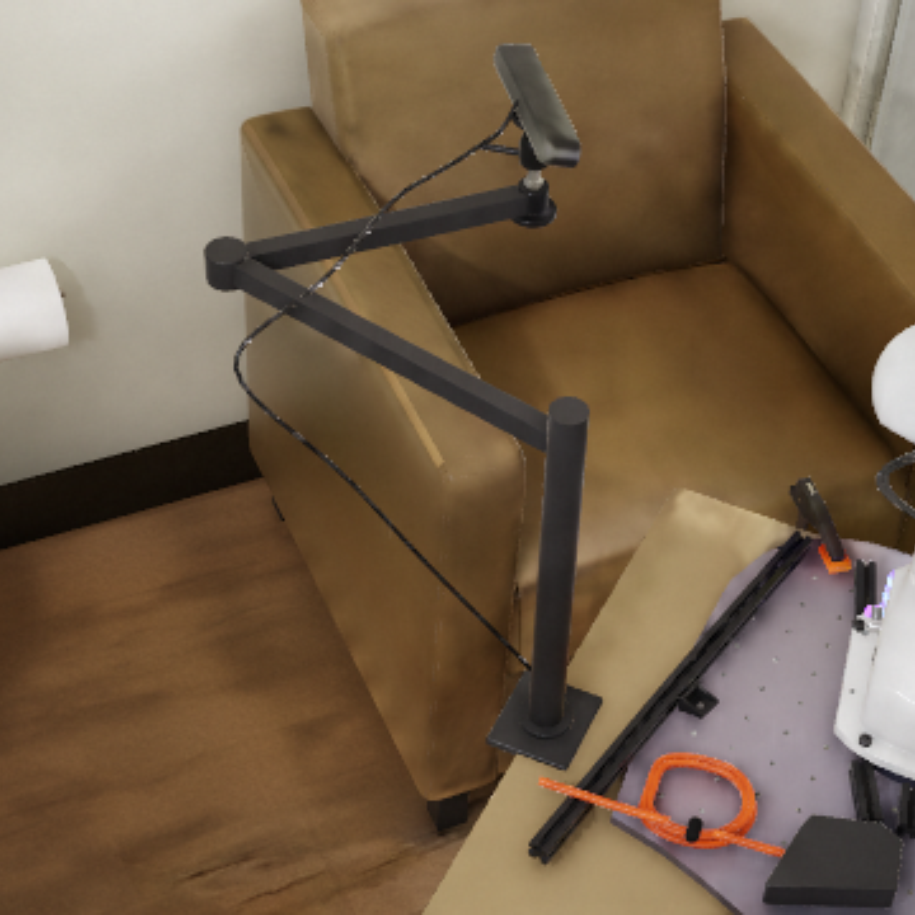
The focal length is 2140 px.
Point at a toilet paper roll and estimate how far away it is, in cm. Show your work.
Location: (16, 321)
Edges: (8, 267), (30, 355)
Size in the image = √((30 − 8)² + (355 − 267)²) = 91 px
Actual size ≈ 12.0 cm
Depth = focal length × actual size / size in the image = 2140 × 12.0 / 91 = 282.2 cm
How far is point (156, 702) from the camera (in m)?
3.033
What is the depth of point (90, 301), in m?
2.984
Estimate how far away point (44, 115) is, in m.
2.745
